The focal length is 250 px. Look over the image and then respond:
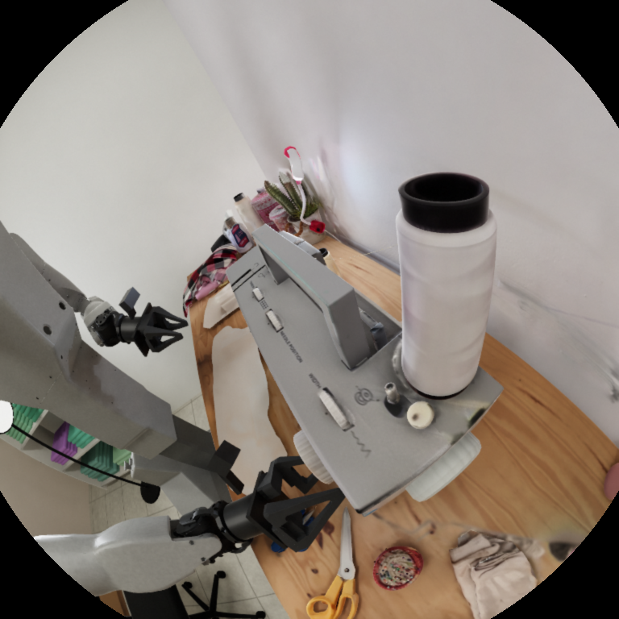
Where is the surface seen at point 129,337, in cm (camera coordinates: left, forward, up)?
(38.9, 43.3, -6.0)

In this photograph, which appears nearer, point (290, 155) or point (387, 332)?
point (387, 332)

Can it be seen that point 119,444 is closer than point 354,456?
No

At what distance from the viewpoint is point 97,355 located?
0.521 meters

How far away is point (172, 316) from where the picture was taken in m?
0.466

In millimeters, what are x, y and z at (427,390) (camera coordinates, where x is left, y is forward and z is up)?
(-66, 122, -45)

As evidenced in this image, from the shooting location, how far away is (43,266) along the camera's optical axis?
1.471ft

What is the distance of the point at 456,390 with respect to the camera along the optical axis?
0.379 feet

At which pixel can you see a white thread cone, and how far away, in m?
(431,244), 0.066 m

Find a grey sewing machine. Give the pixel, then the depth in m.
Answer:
(373,411), 0.141 m

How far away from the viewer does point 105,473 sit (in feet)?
3.139

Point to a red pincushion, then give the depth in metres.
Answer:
[393, 562], 0.182 metres

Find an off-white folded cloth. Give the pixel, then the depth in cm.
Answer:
[471, 535], 19.2 cm

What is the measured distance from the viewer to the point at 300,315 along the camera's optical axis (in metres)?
0.224

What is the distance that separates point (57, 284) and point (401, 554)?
1089 millimetres

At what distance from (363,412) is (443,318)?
8.7cm

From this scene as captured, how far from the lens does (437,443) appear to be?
111mm

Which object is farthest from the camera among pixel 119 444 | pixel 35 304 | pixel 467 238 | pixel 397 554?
pixel 119 444

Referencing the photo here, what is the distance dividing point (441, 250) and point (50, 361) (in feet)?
2.206

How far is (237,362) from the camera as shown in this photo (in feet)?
2.059

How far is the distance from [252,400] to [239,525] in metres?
0.327

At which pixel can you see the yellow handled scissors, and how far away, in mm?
(345, 552), 248 mm
